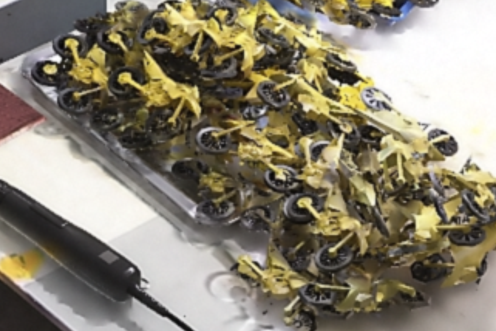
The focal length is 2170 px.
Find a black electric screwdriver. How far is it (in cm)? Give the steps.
Pixel: (78, 243)
Edges: (58, 262), (82, 228)
Span in the image = sqrt((82 - 58)**2 + (262 - 228)**2) = 42 px
Real span ~ 4.0 cm
Distance = focal length * real span / span in the image = 2170 * 4.0 / 42 = 206.7 cm
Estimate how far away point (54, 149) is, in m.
2.296
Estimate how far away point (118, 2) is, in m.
2.486
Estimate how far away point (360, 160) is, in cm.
218.7
